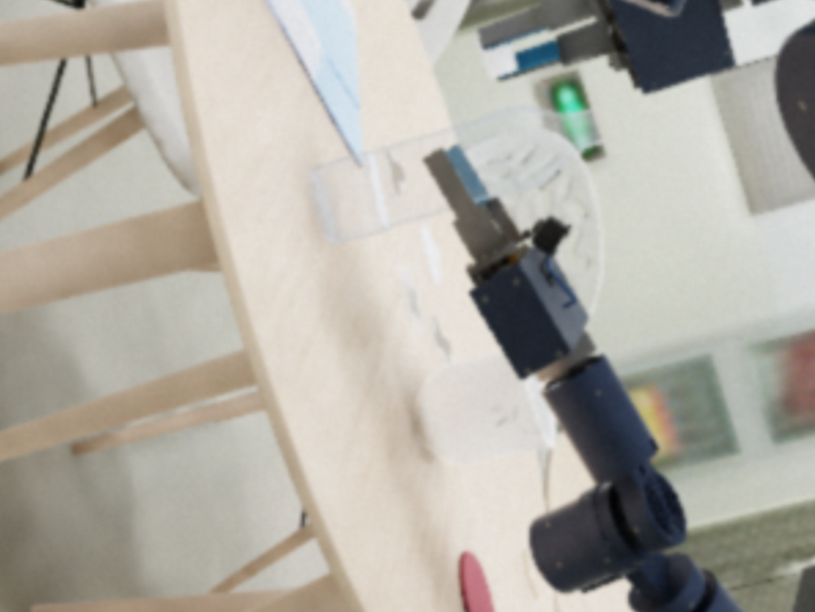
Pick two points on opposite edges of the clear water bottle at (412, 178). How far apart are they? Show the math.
Physical size ≈ 21.8 cm
Opposite edges: (312, 207), (598, 126)
Size in the image = √((598 - 312)² + (207 - 126)²) = 297 px
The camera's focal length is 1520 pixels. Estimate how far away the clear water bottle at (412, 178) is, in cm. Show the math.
Distance from the camera = focal length · physical size / size in the image = 1520 · 21.8 / 297 = 111.6 cm
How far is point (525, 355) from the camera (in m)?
1.075
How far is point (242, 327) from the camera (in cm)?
94.5
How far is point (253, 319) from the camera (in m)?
0.945
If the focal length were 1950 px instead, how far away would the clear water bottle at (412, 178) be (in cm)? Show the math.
Distance from the camera = focal length · physical size / size in the image = 1950 · 21.8 / 297 = 143.1 cm
